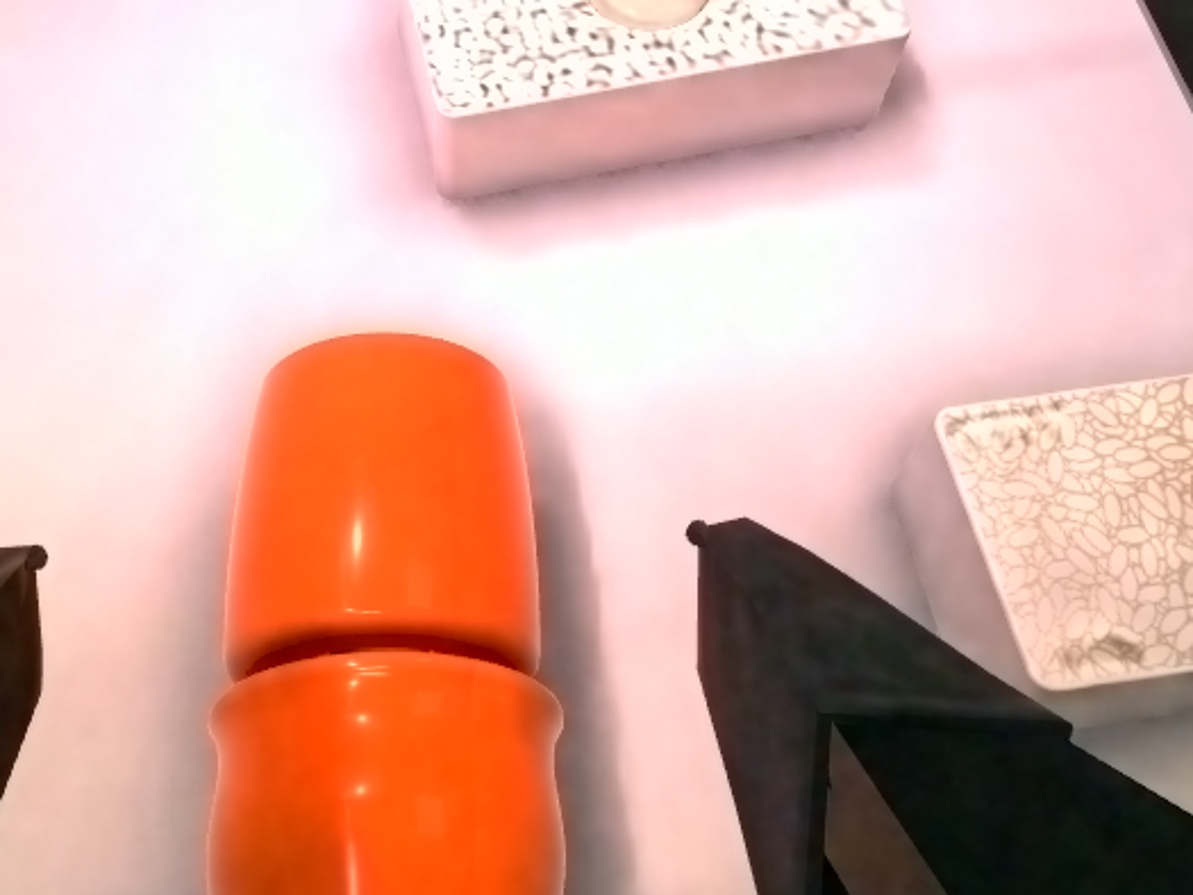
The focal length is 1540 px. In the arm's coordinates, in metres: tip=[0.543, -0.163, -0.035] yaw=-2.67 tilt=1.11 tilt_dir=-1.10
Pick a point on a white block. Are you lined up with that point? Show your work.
White block: at (1103, 532)
Where the gripper would land, going straight down: (383, 716)
Offset right in the picture ≈ 0.085 m
Offset up in the picture ≈ 0.026 m
Picture right, in the arm's axes = (cos(yaw), sin(yaw)) = (cos(-2.67), sin(-2.67)) = (-0.891, -0.454)
Picture up, in the arm's axes = (-sin(yaw), cos(yaw)) = (0.454, -0.891)
Move = offset right × picture right + offset up × picture up = 0.085 × (-0.891, -0.454) + 0.026 × (0.454, -0.891) = (-0.064, -0.062) m
Target = tip + move = (0.543, -0.163) + (-0.064, -0.062) = (0.479, -0.225) m
Distance to move = √((-0.064)² + (-0.062)²) = 0.089 m
Lined up (within 0.02 m)? 0.089 ≥ 0.02, so no
